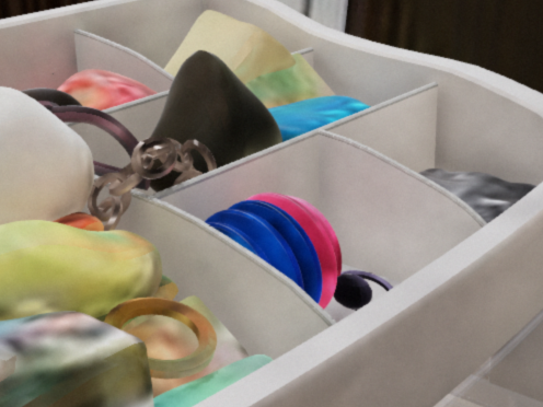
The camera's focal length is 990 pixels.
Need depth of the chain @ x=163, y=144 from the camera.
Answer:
20.9 centimetres.
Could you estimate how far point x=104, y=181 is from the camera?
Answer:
20.7 centimetres.
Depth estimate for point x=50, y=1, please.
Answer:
102.6 centimetres.
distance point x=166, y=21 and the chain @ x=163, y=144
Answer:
12.6 centimetres.
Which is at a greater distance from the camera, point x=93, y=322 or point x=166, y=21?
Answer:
Point x=166, y=21.
